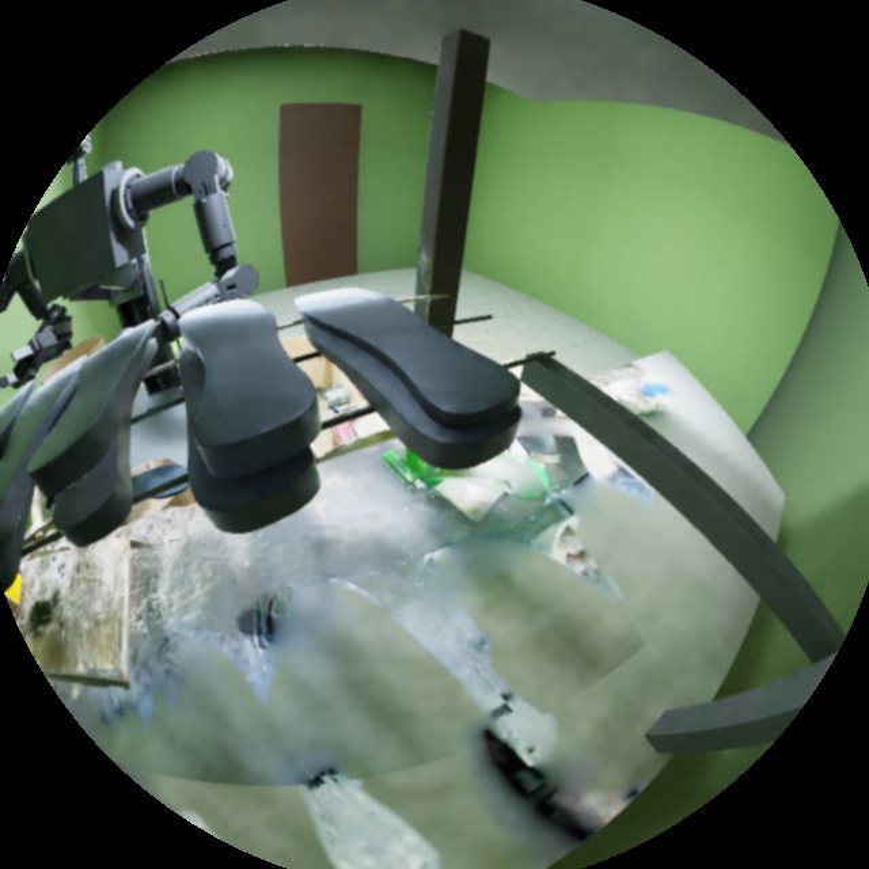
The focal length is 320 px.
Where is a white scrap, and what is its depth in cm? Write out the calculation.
Location: (460, 493)
Edges: (448, 478), (490, 508)
Span in the image = sqrt((490 - 448)^2 + (508 - 478)^2) = 52 px
Actual span ≈ 7.6 cm
Depth = focal length * actual span / span in the image = 320 * 7.6 / 52 = 46.8 cm
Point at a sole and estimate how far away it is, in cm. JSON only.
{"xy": [235, 435], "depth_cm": 10.9}
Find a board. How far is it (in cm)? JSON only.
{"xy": [112, 588], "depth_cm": 23.4}
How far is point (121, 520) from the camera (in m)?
0.104
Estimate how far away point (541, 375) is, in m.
0.268
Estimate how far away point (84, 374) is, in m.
0.138
